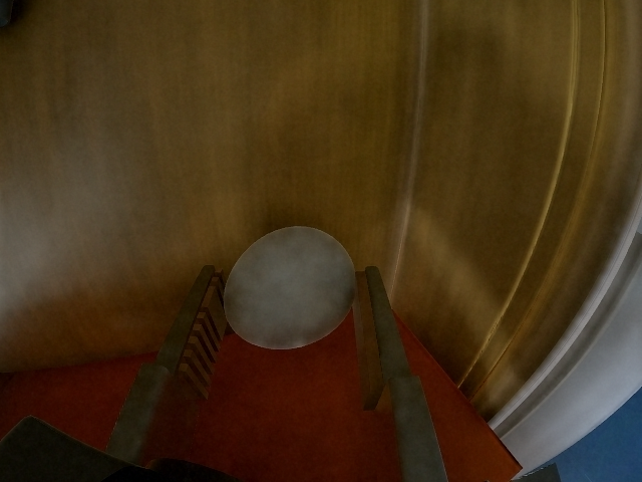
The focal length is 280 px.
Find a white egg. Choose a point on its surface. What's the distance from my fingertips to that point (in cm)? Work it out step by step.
Where the fingertips would meet: pixel (289, 286), depth ≈ 8.9 cm
White egg: pixel (294, 300), depth ≈ 7.1 cm
Ahead = object depth - fingertip depth = 7.1 - 8.9 = -1.8 cm
Right of the fingertips ≈ 0.3 cm
Down from the fingertips ≈ 0.1 cm
Total distance = √(ahead² + right² + down²) = √((-1.8)² + 0.3² + 0.1²) = 1.8 cm
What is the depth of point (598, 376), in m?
0.089
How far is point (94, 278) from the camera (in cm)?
8.9
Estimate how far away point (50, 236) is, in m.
0.073
